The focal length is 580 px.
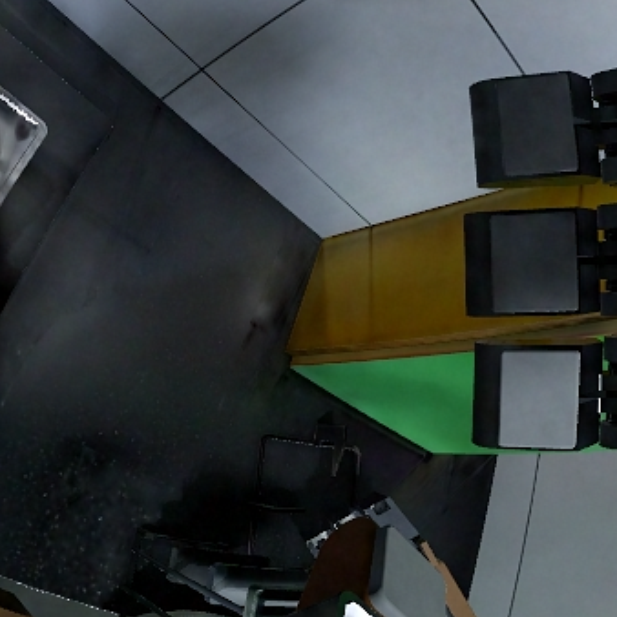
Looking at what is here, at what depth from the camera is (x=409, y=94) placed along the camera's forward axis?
54.0cm

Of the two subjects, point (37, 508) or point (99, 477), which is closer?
point (37, 508)

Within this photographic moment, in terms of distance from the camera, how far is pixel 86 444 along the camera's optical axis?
0.558 m

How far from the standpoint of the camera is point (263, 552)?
27.18 inches

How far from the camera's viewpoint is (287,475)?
0.734 meters

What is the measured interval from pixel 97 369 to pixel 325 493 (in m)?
0.365

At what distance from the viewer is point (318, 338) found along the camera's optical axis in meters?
0.723

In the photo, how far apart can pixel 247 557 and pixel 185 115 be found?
51.4 centimetres

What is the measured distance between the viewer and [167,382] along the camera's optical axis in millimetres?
633

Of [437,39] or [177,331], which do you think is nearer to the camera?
[437,39]

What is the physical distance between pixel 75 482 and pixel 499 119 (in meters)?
0.546

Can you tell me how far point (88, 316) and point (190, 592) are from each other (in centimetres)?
33.2

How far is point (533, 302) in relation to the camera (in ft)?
0.466

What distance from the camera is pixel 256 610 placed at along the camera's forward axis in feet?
1.351

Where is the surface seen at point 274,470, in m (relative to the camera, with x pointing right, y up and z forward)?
(-0.045, -0.207, 0.721)

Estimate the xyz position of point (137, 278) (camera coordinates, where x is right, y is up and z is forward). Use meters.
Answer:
(-0.189, 0.030, 0.622)

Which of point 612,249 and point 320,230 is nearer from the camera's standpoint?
point 612,249
